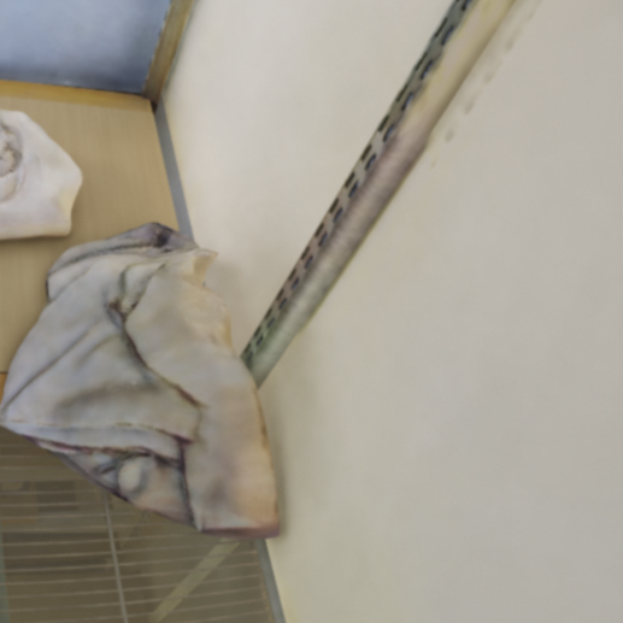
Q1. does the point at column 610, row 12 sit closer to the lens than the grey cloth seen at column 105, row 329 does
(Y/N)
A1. Y

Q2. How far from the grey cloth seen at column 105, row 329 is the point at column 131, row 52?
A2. 608 mm

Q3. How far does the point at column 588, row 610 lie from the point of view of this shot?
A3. 397 mm

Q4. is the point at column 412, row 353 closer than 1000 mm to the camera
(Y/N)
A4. Y

